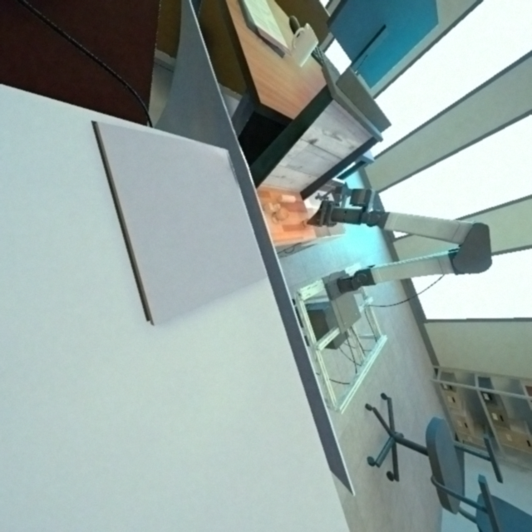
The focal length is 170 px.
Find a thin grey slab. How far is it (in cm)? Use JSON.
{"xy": [192, 231], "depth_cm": 29.0}
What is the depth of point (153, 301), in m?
0.232
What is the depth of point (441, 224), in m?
0.465
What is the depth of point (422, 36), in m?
0.974
